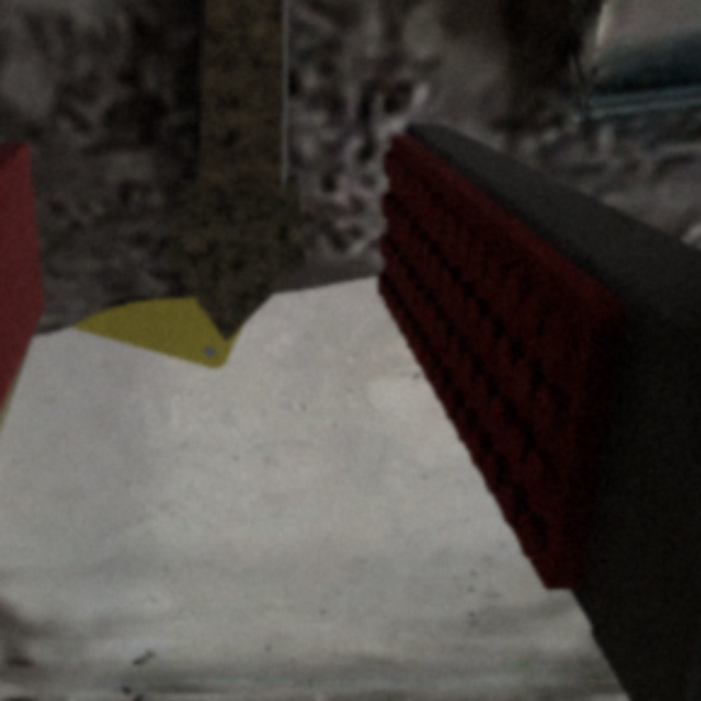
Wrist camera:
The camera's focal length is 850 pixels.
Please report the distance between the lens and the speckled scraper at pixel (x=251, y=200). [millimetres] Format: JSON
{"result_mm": 162}
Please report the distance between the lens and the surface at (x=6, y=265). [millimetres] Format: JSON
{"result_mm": 83}
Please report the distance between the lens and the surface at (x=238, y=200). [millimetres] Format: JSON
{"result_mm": 162}
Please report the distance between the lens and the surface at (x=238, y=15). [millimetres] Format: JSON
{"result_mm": 135}
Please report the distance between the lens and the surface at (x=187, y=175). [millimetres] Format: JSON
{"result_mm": 159}
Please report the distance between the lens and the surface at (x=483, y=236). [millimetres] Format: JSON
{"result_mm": 72}
